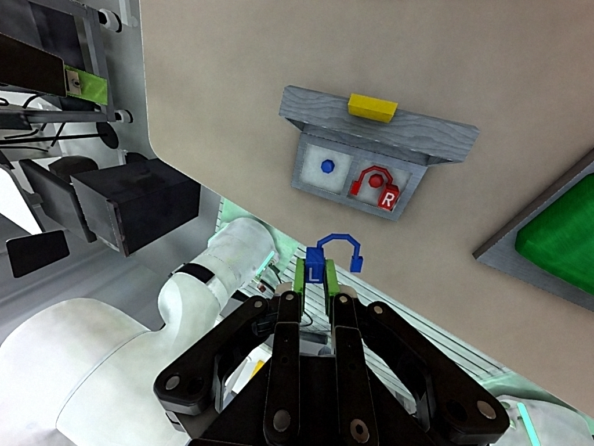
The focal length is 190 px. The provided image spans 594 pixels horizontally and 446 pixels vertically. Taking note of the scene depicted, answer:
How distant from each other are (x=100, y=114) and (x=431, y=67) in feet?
6.466

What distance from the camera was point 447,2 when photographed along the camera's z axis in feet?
0.513

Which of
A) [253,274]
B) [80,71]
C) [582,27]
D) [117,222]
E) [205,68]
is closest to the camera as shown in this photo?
[582,27]

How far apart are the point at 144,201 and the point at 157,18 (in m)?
1.198

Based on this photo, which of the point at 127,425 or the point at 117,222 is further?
the point at 117,222

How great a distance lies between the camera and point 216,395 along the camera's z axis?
0.080 metres

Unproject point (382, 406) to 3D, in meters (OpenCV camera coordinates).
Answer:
(0.031, 0.067, 0.070)

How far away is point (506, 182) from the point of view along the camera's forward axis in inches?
7.69

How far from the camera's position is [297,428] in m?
0.061

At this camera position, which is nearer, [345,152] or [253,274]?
[345,152]

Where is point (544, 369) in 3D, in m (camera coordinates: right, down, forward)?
(0.357, 0.211, 0.276)

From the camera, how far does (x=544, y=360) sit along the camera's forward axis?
0.886 feet

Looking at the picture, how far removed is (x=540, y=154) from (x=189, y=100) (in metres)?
0.411

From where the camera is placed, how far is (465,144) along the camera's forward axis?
131 millimetres

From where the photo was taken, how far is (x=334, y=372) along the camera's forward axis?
0.080 m

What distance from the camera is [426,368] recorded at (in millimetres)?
81

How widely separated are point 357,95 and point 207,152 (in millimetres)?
261
